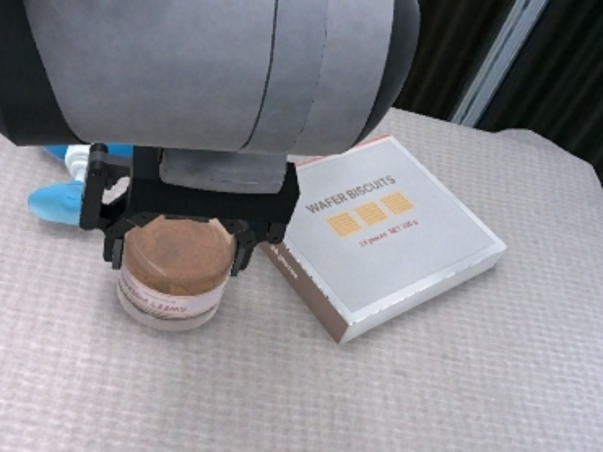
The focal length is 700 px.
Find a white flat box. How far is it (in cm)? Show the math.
Position in the image: (343, 239)
Edges: (314, 159), (426, 300)
Apparent span = √((426 - 314)² + (300 - 159)²) = 180 px
Real span ≈ 17.0 cm
Distance from the camera = focal length · real span / apparent span = 700 · 17.0 / 180 = 66.1 cm
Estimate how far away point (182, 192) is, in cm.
37.0
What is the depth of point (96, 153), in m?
0.445
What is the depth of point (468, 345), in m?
0.608
